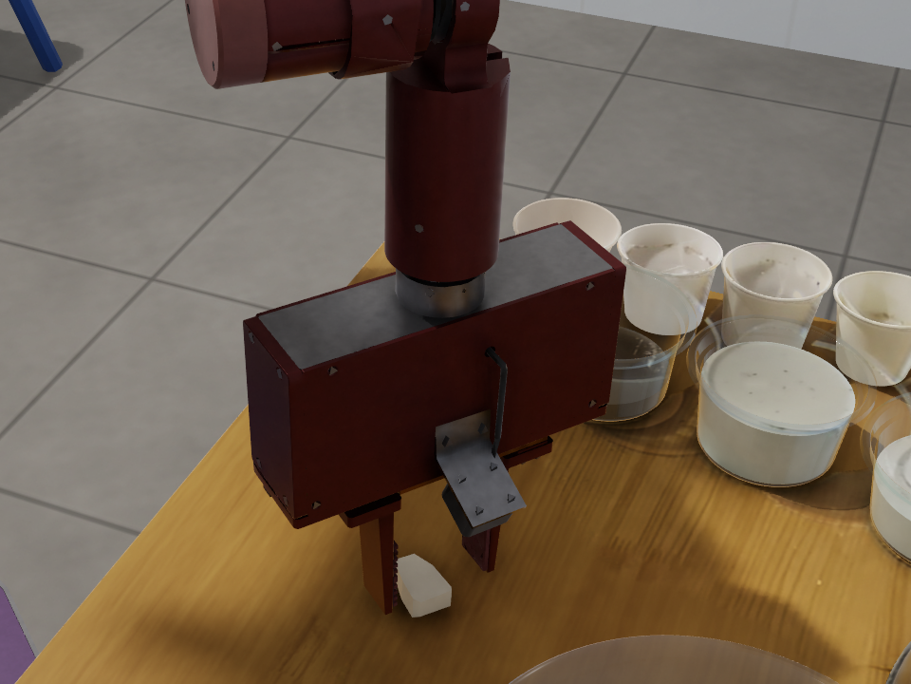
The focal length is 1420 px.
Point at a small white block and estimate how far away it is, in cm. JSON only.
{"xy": [422, 579], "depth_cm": 69.8}
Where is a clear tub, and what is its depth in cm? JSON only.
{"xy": [783, 429], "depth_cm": 73.1}
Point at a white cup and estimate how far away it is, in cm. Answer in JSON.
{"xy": [899, 334], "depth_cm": 81.0}
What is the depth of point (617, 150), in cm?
206.6
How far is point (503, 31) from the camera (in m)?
2.39
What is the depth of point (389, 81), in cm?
52.8
